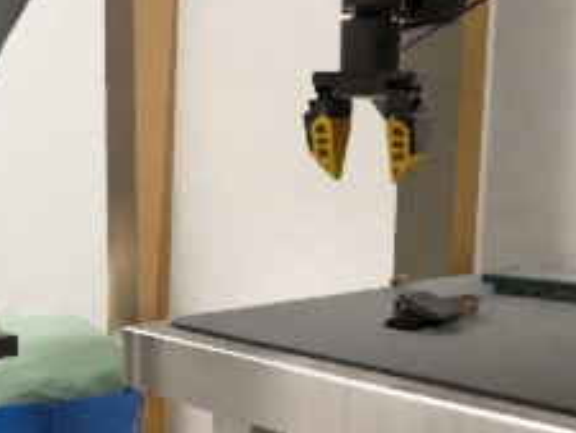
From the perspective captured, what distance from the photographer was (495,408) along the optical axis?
0.329 metres

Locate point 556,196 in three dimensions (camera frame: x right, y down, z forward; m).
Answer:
(0.346, -0.024, 0.963)

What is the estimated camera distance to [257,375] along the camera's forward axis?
0.420 meters

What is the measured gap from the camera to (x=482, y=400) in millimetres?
341

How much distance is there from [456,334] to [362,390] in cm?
13.3

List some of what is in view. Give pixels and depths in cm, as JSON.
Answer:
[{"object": "black smartwatch", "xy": [439, 316], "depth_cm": 48.8}, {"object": "green rectangular slab", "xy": [531, 280], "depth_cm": 64.6}]

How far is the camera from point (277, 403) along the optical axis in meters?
0.410

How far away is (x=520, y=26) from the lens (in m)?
0.999

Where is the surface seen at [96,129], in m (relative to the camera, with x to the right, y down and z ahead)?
(-0.396, -0.174, 1.648)

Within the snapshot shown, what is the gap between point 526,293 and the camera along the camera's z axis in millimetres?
650

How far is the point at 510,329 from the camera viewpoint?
50.4 centimetres

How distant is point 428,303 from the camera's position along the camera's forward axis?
504mm
